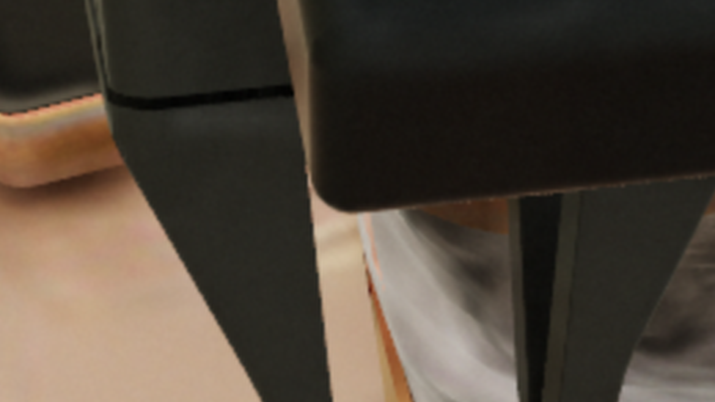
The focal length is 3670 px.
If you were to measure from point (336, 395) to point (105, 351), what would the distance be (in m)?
0.045

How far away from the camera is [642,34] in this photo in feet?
1.034

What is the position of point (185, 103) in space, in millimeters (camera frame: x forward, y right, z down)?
(393, -18, -10)

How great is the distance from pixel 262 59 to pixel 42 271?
1.039 ft

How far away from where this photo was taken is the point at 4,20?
0.723m

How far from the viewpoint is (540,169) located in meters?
0.325

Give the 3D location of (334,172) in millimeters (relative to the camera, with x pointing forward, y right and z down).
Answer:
(323, -2, -3)

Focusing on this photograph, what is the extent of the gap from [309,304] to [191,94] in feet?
0.101

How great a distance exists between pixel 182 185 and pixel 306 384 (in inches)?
1.35

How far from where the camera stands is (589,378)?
1.397 feet

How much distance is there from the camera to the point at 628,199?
40.8 centimetres

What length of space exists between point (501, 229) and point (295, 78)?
327mm

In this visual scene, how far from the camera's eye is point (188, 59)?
0.391 meters

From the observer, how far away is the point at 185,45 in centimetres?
39.0

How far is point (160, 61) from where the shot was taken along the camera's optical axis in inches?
15.36

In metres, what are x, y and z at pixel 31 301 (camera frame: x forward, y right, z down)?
(0.698, -0.062, 0.019)

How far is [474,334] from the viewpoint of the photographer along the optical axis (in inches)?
24.27
